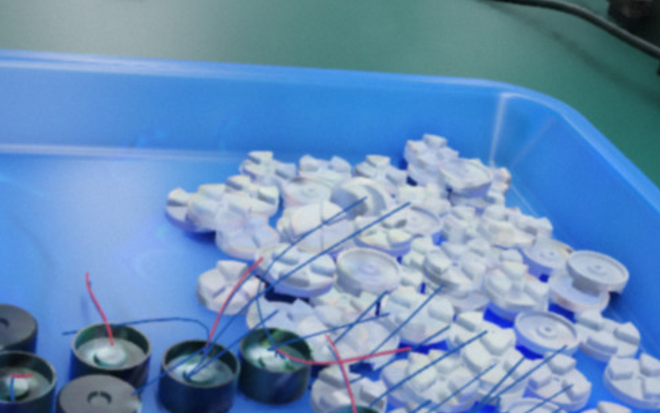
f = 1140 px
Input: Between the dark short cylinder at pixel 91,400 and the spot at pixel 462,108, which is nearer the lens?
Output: The dark short cylinder at pixel 91,400
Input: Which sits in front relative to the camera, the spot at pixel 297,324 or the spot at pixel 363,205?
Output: The spot at pixel 297,324
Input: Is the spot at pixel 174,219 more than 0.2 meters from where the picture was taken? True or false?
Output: True
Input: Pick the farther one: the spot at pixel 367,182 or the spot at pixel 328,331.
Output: The spot at pixel 367,182
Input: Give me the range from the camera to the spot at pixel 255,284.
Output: Approximately 0.330 meters
